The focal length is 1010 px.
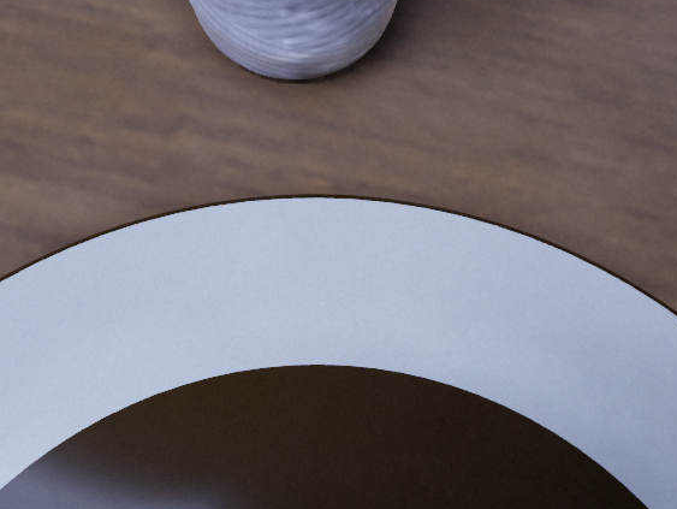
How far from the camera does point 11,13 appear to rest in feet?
0.803

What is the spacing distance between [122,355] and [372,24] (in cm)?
9.0

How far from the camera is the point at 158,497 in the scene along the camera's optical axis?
0.193m

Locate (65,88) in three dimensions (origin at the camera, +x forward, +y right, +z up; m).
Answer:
(0.239, -0.064, 0.039)

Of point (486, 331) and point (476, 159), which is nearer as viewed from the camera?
point (486, 331)

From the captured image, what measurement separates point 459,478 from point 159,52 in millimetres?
123

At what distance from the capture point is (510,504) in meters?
0.193

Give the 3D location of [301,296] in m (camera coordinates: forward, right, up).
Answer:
(0.207, -0.008, -0.009)

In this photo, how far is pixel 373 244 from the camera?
218 mm

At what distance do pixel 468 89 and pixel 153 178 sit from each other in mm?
77

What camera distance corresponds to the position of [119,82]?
0.786ft

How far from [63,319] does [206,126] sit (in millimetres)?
57

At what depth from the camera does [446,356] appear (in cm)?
20.3

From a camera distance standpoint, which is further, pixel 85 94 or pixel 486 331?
pixel 85 94

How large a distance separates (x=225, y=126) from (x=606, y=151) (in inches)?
3.53

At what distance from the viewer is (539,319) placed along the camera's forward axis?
0.688ft

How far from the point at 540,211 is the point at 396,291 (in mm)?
45

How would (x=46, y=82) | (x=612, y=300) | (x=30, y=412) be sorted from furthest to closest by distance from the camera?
1. (x=46, y=82)
2. (x=612, y=300)
3. (x=30, y=412)

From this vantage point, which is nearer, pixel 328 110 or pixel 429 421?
pixel 429 421

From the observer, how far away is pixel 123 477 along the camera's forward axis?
19.4cm

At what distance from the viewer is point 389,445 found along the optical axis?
0.645ft

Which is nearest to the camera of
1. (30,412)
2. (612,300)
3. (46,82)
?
(30,412)

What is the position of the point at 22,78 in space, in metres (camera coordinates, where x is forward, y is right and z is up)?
(0.239, -0.074, 0.041)
